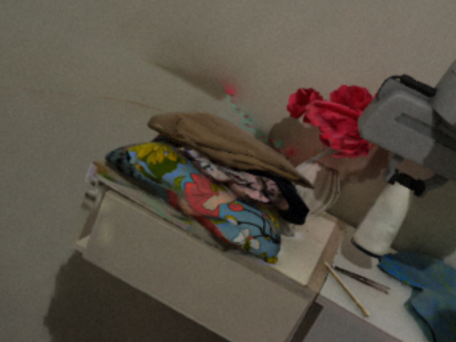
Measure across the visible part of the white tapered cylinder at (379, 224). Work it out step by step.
True span: about 11.9 cm
Opposite edges: (364, 253), (406, 174)
Apparent span = sqrt((406 - 364)^2 + (253 - 174)^2) = 89 px
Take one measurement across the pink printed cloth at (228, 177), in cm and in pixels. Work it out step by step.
True span: about 12.7 cm
Opposite edges: (191, 163), (285, 199)
Apparent span = sqrt((285 - 191)^2 + (199 - 163)^2) = 101 px
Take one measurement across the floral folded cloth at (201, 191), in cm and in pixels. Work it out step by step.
True span: about 22.4 cm
Opposite edges: (130, 144), (280, 245)
Apparent span = sqrt((280 - 130)^2 + (245 - 144)^2) = 181 px
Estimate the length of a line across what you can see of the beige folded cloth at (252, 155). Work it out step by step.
True span: about 21.8 cm
Opposite edges: (161, 113), (311, 182)
Apparent span = sqrt((311 - 161)^2 + (182 - 113)^2) = 165 px
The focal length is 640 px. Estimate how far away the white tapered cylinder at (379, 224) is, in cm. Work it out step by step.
Depth = focal length * true span / apparent span = 640 * 11.9 / 89 = 85.6 cm
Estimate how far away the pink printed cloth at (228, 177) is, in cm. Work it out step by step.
Depth = focal length * true span / apparent span = 640 * 12.7 / 101 = 80.5 cm
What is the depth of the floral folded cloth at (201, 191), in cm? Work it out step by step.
Depth = focal length * true span / apparent span = 640 * 22.4 / 181 = 79.2 cm
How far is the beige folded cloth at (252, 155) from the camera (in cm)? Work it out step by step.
Depth = focal length * true span / apparent span = 640 * 21.8 / 165 = 84.6 cm
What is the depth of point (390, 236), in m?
0.85
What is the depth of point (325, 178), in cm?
97.8
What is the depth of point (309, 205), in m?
0.99
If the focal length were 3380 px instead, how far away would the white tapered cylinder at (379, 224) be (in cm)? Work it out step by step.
Depth = focal length * true span / apparent span = 3380 * 11.9 / 89 = 451.9 cm
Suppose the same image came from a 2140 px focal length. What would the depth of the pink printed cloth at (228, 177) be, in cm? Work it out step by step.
Depth = focal length * true span / apparent span = 2140 * 12.7 / 101 = 269.1 cm
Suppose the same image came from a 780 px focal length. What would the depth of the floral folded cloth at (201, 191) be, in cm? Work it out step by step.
Depth = focal length * true span / apparent span = 780 * 22.4 / 181 = 96.5 cm
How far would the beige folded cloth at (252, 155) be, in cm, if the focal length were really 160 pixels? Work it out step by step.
Depth = focal length * true span / apparent span = 160 * 21.8 / 165 = 21.1 cm
